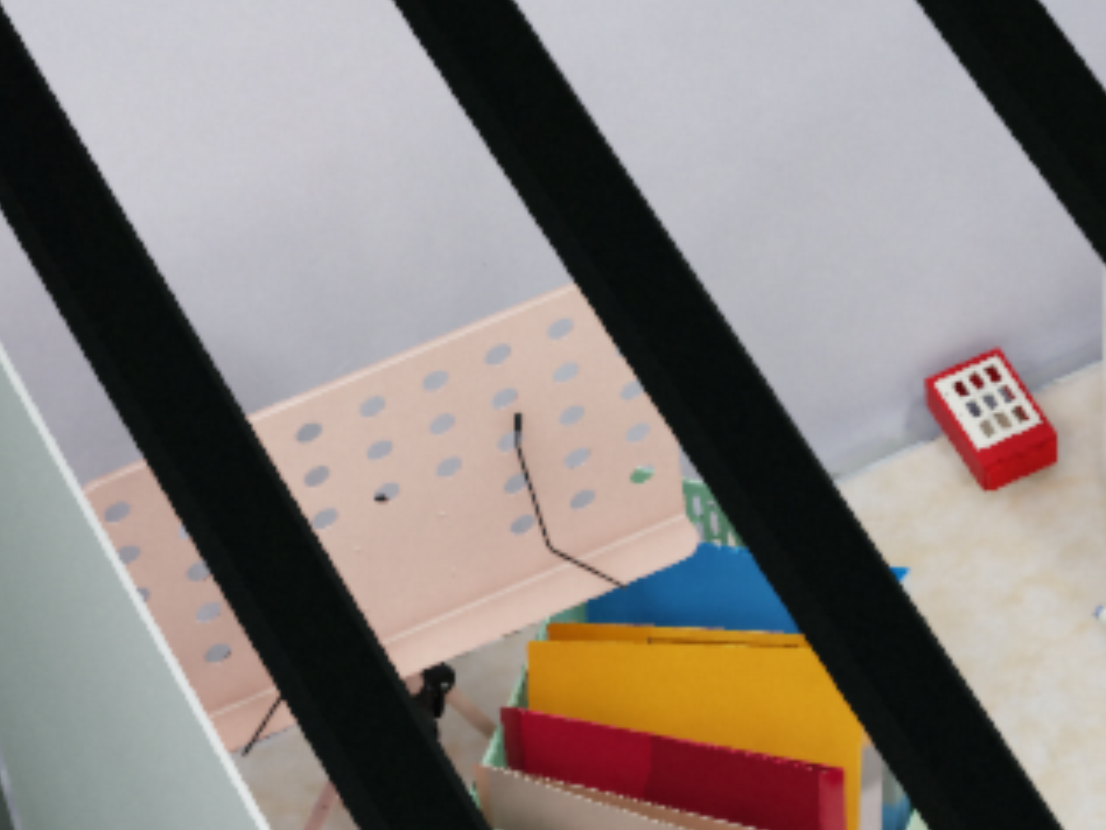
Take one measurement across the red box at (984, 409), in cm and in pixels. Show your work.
Real size ≈ 10.7 cm
Edge pixels: (955, 365), (1028, 475)
Size in pixels = √((1028 - 955)² + (475 - 365)²) = 132 px
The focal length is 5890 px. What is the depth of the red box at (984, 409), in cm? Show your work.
Distance from the camera = focal length · real size / size in pixels = 5890 · 10.7 / 132 = 477.4 cm
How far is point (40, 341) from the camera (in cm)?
405.4
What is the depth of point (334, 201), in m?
4.082
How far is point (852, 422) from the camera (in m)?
4.558
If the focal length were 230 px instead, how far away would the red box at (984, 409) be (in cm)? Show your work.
Distance from the camera = focal length · real size / size in pixels = 230 · 10.7 / 132 = 18.6 cm
